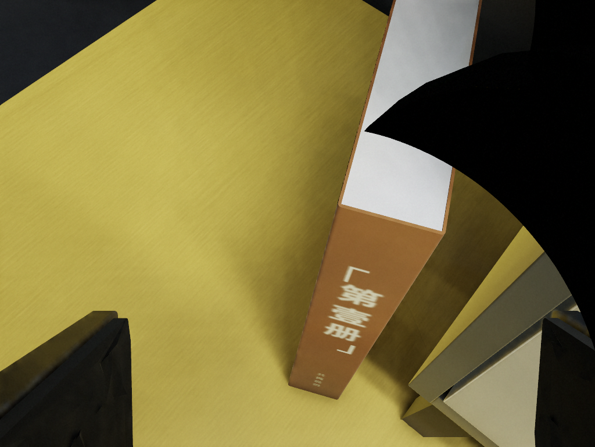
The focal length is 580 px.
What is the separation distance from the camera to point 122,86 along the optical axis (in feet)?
1.876

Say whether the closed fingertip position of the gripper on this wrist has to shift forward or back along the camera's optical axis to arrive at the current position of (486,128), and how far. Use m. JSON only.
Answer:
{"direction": "back", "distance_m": 0.075}

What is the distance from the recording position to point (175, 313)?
46.5 cm

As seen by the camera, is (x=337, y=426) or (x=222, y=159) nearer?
(x=337, y=426)

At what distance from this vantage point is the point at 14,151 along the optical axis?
52.6 centimetres

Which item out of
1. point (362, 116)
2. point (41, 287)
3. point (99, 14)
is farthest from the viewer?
point (99, 14)

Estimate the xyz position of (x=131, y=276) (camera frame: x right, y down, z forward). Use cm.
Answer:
(-13.6, 4.4, 47.7)

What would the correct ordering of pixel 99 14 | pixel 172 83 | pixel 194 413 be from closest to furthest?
1. pixel 194 413
2. pixel 172 83
3. pixel 99 14

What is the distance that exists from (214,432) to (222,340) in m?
0.068

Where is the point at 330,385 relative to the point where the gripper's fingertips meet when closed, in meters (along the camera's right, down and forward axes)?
(0.017, 0.089, 0.321)

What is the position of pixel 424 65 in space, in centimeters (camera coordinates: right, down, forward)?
(5.5, -6.8, 25.0)

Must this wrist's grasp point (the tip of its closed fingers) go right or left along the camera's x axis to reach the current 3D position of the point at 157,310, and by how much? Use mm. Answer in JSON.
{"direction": "left", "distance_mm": 118}

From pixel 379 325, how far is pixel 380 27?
0.441 metres

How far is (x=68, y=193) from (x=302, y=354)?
27.0 cm

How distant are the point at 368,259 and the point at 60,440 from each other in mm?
184

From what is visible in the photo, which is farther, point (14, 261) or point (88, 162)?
point (88, 162)

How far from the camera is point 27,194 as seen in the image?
50.5 cm

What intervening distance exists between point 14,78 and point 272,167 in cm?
99.1

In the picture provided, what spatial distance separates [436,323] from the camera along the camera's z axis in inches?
18.86

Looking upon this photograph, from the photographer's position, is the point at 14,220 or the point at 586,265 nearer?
the point at 586,265

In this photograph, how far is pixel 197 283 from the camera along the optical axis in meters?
0.479

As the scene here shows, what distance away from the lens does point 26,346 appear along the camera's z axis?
1.451 ft

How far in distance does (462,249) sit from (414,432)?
166 mm

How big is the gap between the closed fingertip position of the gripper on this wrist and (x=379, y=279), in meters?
0.162

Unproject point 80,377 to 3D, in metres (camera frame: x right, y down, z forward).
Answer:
(-0.026, 0.019, 0.070)

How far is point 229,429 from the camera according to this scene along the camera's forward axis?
42.6 centimetres

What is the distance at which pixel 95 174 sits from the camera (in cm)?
52.1
